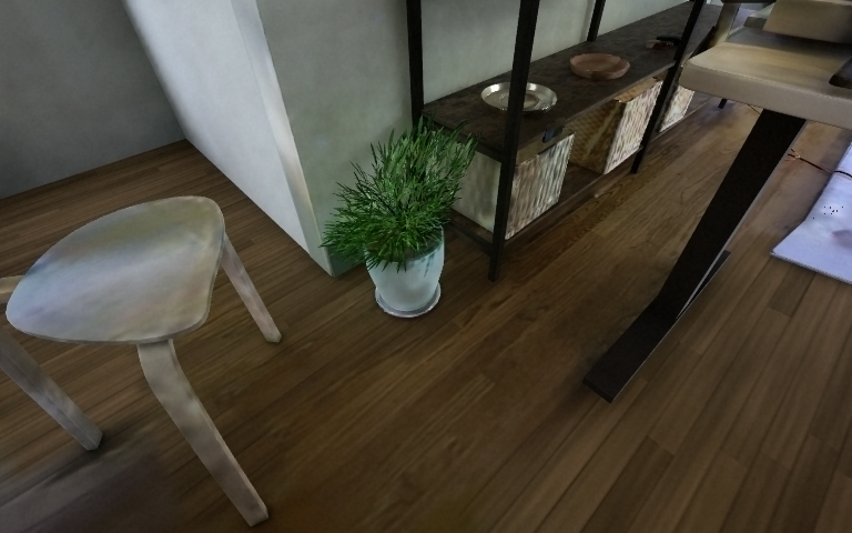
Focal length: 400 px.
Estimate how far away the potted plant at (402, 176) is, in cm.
96.4
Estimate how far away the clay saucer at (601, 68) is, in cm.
118.6
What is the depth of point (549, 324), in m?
1.068
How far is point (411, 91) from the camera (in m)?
1.047
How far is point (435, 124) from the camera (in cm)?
104.2
